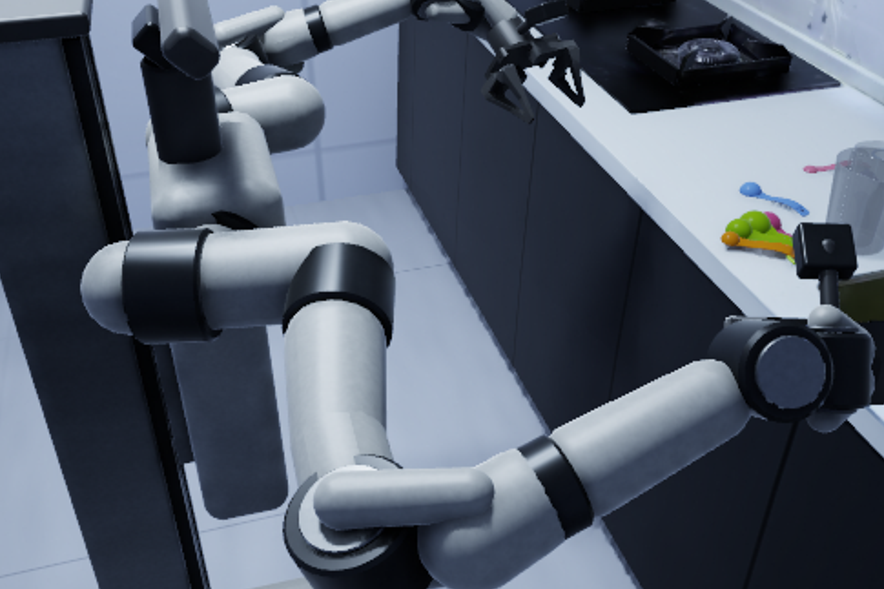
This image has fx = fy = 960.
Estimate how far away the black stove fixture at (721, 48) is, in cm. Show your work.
True size ≈ 24.2 cm
Opposite edges: (638, 59), (770, 43)
Size in pixels = √((770 − 638)² + (59 − 43)²) = 133 px
Depth = focal length × true size ÷ size in pixels = 960 × 24.2 ÷ 133 = 174.7 cm
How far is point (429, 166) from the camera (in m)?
2.66
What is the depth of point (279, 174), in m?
2.94
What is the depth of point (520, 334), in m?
2.12
